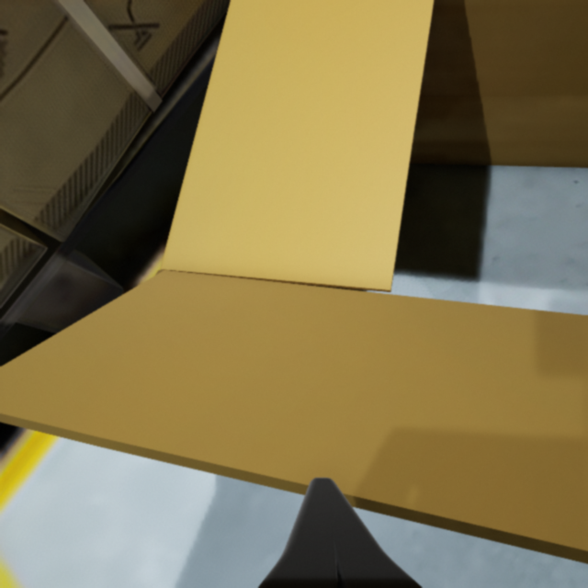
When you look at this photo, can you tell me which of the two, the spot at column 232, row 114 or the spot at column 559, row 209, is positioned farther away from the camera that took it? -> spot at column 559, row 209
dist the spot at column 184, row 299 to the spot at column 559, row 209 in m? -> 0.479
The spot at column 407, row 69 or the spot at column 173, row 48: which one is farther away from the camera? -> spot at column 173, row 48
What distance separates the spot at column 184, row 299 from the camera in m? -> 0.249
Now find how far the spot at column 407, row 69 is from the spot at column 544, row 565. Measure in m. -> 0.461
